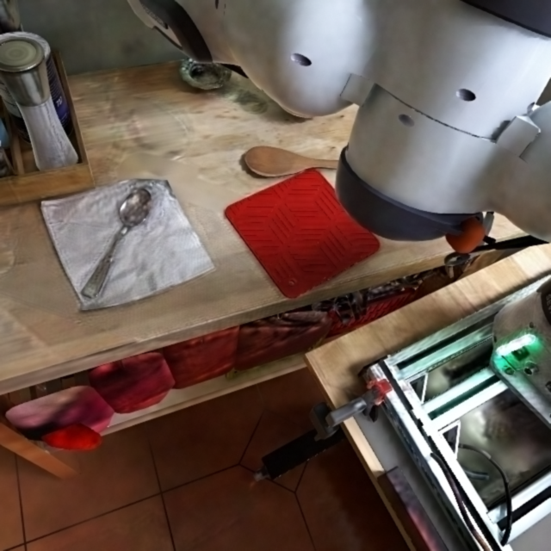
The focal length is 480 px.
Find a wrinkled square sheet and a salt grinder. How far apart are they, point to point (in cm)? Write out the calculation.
Wrinkled square sheet: pixel (142, 248), depth ≈ 70.1 cm
Salt grinder: pixel (53, 143), depth ≈ 69.5 cm
Gap in the image plane ≈ 19.7 cm
Depth gap = 70.1 - 69.5 = 0.6 cm
Total distance = sqrt(gap in the image plane^2 + depth gap^2) = sqrt(19.7^2 + 0.6^2) = 19.7 cm
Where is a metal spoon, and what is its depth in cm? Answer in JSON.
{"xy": [132, 217], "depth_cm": 72.3}
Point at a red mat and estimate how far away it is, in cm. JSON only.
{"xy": [281, 216], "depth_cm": 76.2}
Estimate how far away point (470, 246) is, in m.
0.353
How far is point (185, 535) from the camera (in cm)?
132.5
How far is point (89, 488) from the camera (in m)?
1.353
